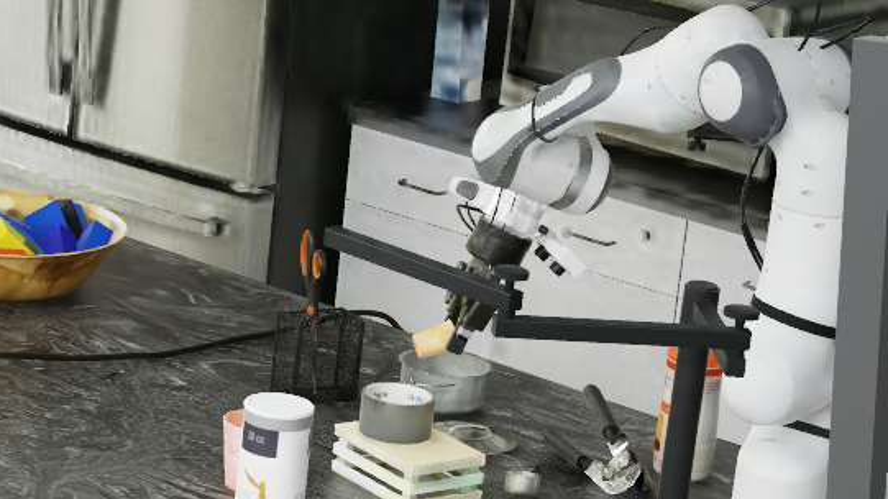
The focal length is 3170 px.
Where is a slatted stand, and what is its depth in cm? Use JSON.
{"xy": [447, 448], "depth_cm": 377.3}
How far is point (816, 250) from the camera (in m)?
3.60
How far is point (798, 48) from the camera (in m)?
3.63
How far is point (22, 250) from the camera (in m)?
4.28
